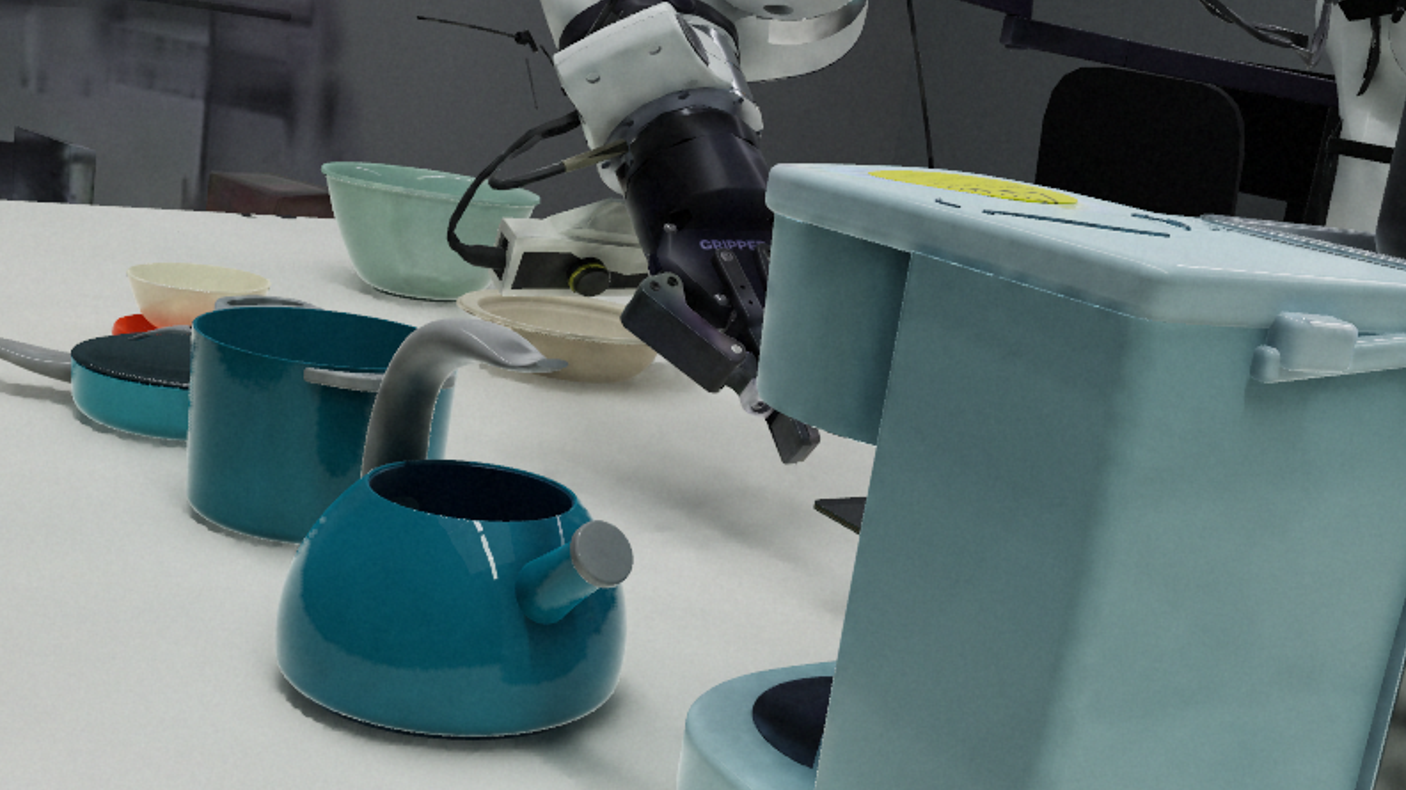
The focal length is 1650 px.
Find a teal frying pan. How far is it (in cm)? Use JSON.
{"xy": [121, 398], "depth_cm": 79.7}
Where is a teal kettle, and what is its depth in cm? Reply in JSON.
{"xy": [441, 563], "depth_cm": 53.1}
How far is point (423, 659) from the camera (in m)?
0.525
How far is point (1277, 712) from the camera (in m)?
0.419
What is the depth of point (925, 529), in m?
0.391
